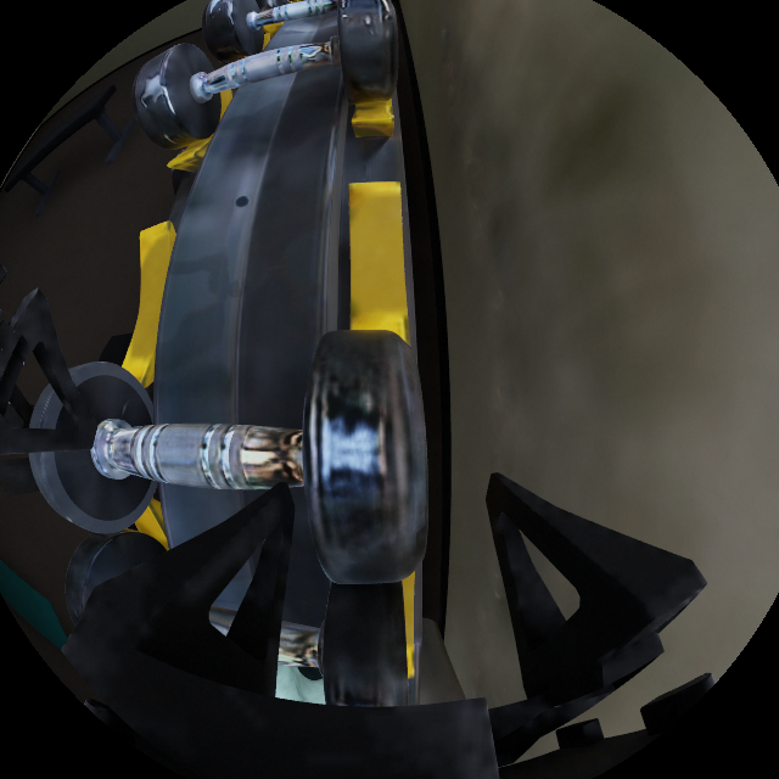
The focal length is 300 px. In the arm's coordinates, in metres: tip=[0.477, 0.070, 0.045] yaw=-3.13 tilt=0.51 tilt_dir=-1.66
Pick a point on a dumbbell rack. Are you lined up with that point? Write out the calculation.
Dumbbell rack: pixel (379, 276)
Where the gripper would land: (381, 459)
Gap right in the image ≈ 0.004 m
Gap up in the image ≈ 0.123 m
Image right, in the arm's axes = (cos(yaw), sin(yaw)) = (cos(-3.13), sin(-3.13)) = (-1.000, -0.012)
Image up, in the arm's axes = (-sin(yaw), cos(yaw)) = (0.012, -1.000)
Move = gap right · image right + gap up · image up = 0.004 · (-1.000, -0.012) + 0.123 · (0.012, -1.000) = (-0.003, -0.123) m
Goal = tip + move = (0.477, 0.070) + (-0.003, -0.123) = (0.474, -0.053) m
Length of the move = √((-0.003)² + (-0.123)²) = 0.123 m
Lined up (within 0.02 m)? 0.123 ≥ 0.02, so no
